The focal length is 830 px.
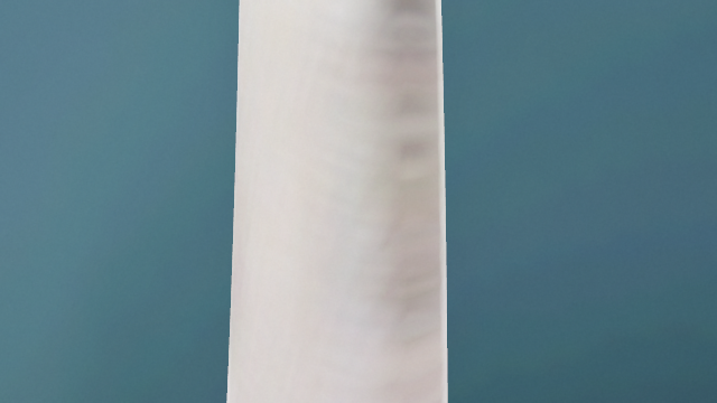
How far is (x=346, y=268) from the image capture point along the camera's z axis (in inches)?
2.95

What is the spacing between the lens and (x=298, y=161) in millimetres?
74

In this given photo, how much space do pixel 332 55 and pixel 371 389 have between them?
30 mm

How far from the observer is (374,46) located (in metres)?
0.073

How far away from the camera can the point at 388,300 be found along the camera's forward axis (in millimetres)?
76

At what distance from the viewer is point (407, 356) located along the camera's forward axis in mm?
78

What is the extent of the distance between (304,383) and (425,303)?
14mm

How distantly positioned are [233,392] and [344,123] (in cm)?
2.9

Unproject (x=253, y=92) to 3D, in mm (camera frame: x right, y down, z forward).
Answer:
(-10, -10, 77)

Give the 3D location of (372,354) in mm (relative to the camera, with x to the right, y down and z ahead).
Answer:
(1, 14, 76)

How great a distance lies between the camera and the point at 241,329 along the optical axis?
0.081 m

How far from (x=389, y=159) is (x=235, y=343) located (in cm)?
2.4

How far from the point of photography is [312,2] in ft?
0.237

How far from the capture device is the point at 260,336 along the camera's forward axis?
7.8cm

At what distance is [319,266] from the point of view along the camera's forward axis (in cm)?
7.5

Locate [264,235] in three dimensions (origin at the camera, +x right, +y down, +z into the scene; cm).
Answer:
(-0.9, 0.3, 7.7)
